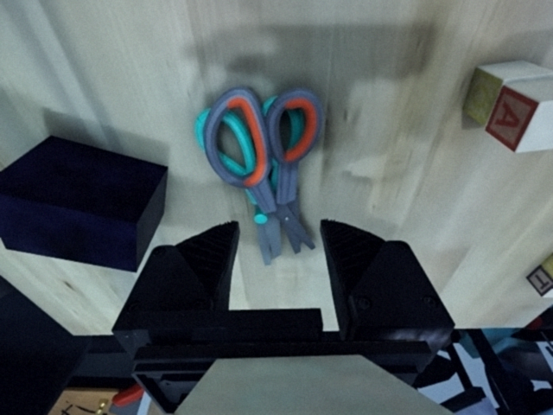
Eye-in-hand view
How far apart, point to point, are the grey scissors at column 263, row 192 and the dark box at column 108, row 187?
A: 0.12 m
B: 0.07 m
A
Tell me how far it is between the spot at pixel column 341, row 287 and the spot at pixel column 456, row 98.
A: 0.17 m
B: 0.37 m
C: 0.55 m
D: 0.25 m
A
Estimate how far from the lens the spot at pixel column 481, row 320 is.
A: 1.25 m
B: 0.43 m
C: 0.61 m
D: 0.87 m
B
